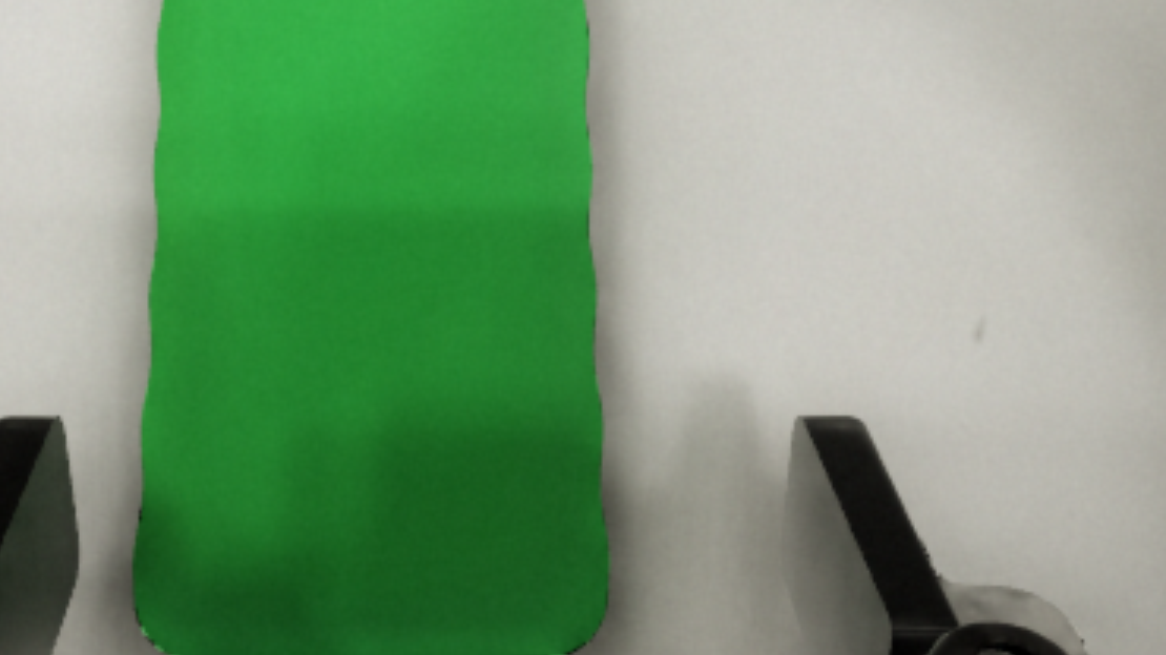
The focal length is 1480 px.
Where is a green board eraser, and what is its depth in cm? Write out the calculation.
Pixel: (348, 177)
Edge pixels: (154, 253), (592, 253)
Size in the image = 592 − 154 = 438 px
Real size ≈ 5.4 cm
Depth = focal length × real size ÷ size in the image = 1480 × 5.4 ÷ 438 = 18.2 cm
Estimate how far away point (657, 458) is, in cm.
19.6
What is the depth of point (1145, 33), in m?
0.211
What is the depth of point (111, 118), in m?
0.207
